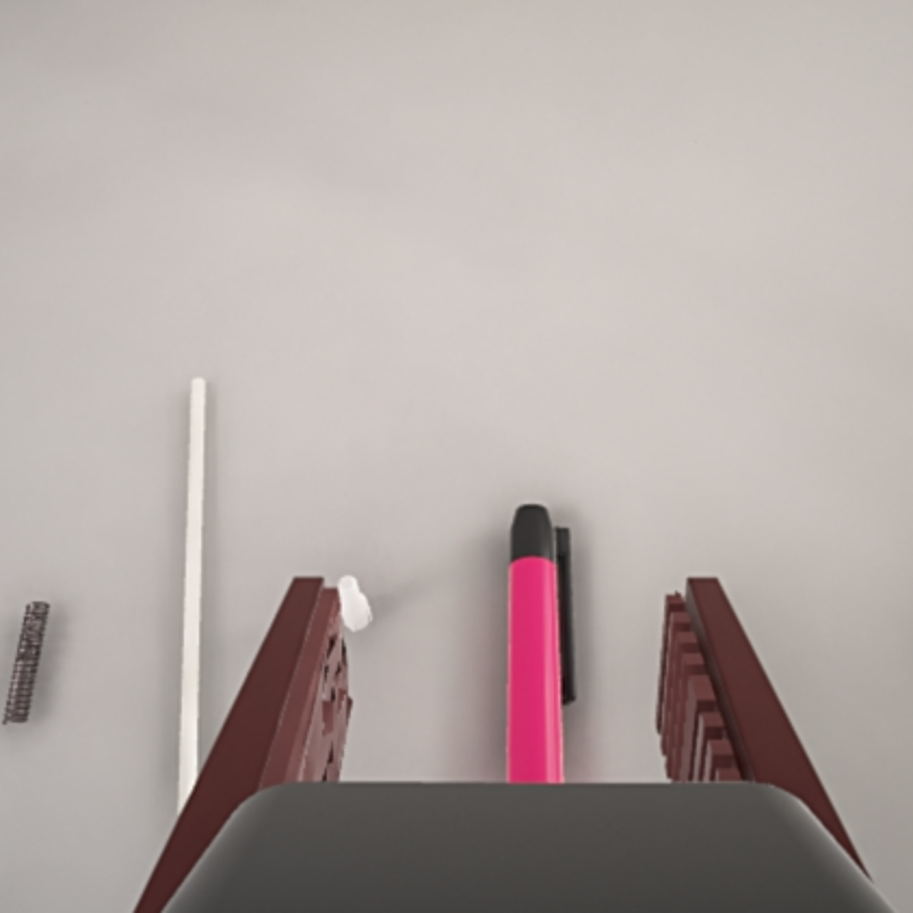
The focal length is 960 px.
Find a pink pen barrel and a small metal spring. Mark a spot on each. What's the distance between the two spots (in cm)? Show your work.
Pink pen barrel: at (541, 699), depth ≈ 17.4 cm
Small metal spring: at (24, 689), depth ≈ 18.4 cm
Gap across the image ≈ 9.9 cm
Depth gap = 18.4 - 17.4 = 1.0 cm
Straight-line distance = sqrt(gap across the image^2 + depth gap^2) = sqrt(9.9^2 + 1.0^2) = 10.0 cm
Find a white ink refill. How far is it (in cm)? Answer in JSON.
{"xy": [197, 390], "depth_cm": 22.1}
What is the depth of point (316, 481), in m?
0.211
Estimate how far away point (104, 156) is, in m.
0.271
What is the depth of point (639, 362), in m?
0.230
